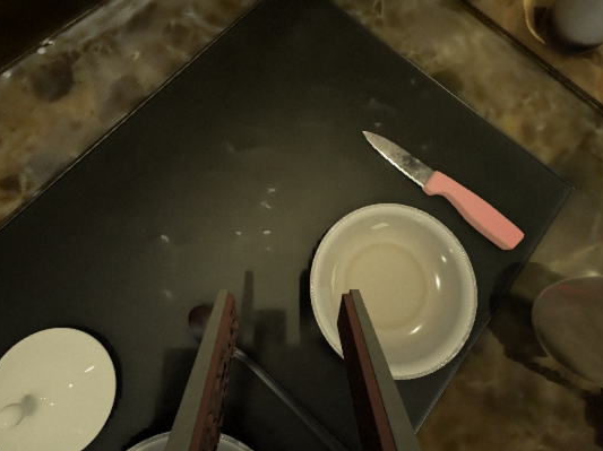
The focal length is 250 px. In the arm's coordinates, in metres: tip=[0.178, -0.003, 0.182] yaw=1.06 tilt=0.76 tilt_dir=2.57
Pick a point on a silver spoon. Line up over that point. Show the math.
Silver spoon: at (247, 360)
Going straight down, the gripper lands at: (277, 288)
Offset right in the image ≈ -0.026 m
Offset up in the image ≈ -0.060 m
Image right, in the arm's axes = (cos(yaw), sin(yaw)) = (cos(1.06), sin(1.06)) = (0.489, 0.872)
Image up, in the arm's axes = (-sin(yaw), cos(yaw)) = (-0.872, 0.489)
Move = offset right × image right + offset up × image up = -0.026 × (0.489, 0.872) + (-0.060) × (-0.872, 0.489) = (0.040, -0.052) m
Target = tip + move = (0.178, -0.003) + (0.040, -0.052) = (0.218, -0.055) m
Length of the move = √(0.040² + (-0.052)²) = 0.066 m
Lined up to begin with (within 0.02 m)? 0.066 ≥ 0.02, so no
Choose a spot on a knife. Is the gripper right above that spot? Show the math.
Knife: at (488, 222)
Going straight down, the gripper lands at: (277, 288)
Offset right in the image ≈ 0.205 m
Offset up in the image ≈ 0.062 m
Image right, in the arm's axes = (cos(yaw), sin(yaw)) = (cos(1.06), sin(1.06)) = (0.489, 0.872)
Image up, in the arm's axes = (-sin(yaw), cos(yaw)) = (-0.872, 0.489)
Move = offset right × image right + offset up × image up = 0.205 × (0.489, 0.872) + 0.062 × (-0.872, 0.489) = (0.046, 0.209) m
Target = tip + move = (0.178, -0.003) + (0.046, 0.209) = (0.224, 0.206) m
Length of the move = √(0.046² + 0.209²) = 0.214 m
Lined up (within 0.02 m)? 0.214 ≥ 0.02, so no
